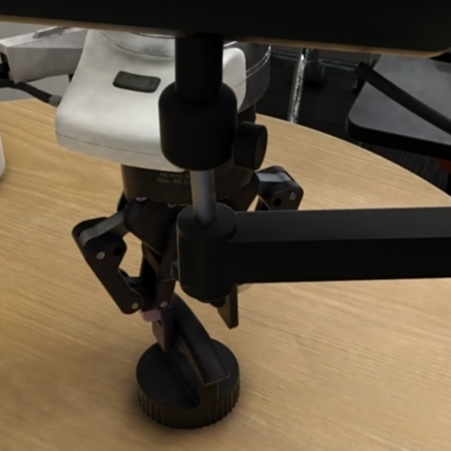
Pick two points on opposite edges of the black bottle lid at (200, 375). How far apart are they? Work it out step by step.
Actual size ≈ 7.0 cm
Endpoints: (147, 348), (239, 395)
Apparent size = √((239 - 147)² + (395 - 348)²) = 103 px
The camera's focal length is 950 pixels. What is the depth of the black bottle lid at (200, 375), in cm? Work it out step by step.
Distance = focal length × actual size / apparent size = 950 × 7.0 / 103 = 64.6 cm
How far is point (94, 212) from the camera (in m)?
0.79
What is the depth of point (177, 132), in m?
0.32
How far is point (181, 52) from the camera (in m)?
0.31
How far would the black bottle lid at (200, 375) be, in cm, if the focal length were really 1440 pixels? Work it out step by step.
Distance = focal length × actual size / apparent size = 1440 × 7.0 / 103 = 97.9 cm
